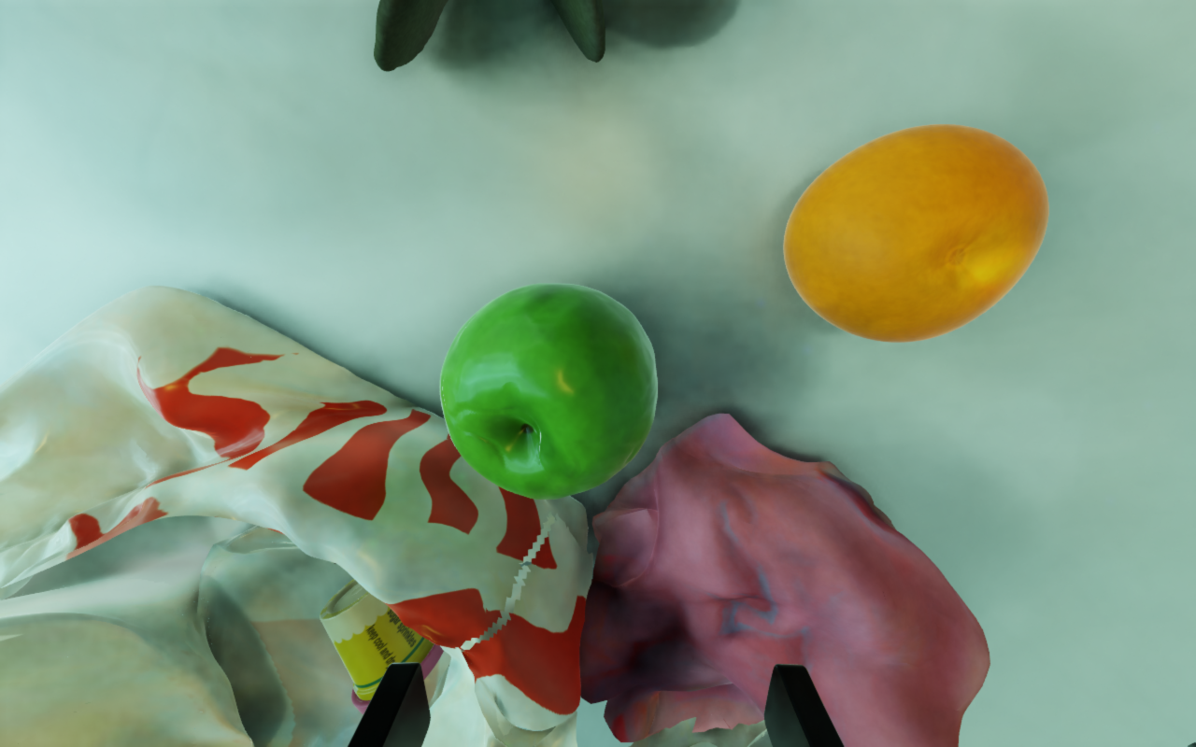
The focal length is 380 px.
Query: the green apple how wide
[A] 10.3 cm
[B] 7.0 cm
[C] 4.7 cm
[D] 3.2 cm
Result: B
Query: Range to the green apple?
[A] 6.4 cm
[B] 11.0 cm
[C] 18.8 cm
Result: B
